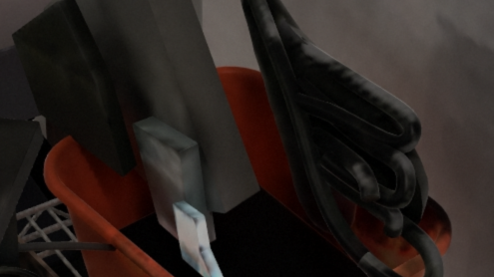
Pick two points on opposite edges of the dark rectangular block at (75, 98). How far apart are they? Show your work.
Physical size ≈ 11.9 cm
Endpoints: (44, 10), (97, 158)
Apparent size = sqrt((97 - 44)^2 + (158 - 10)^2) = 157 px
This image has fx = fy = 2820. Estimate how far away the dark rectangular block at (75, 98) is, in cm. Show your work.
Distance from the camera = focal length * physical size / apparent size = 2820 * 11.9 / 157 = 213.7 cm
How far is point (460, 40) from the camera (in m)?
2.109
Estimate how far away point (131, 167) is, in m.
2.108
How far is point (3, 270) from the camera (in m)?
2.034
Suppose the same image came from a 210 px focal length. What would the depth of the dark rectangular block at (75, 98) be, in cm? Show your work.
Distance from the camera = focal length * physical size / apparent size = 210 * 11.9 / 157 = 15.9 cm
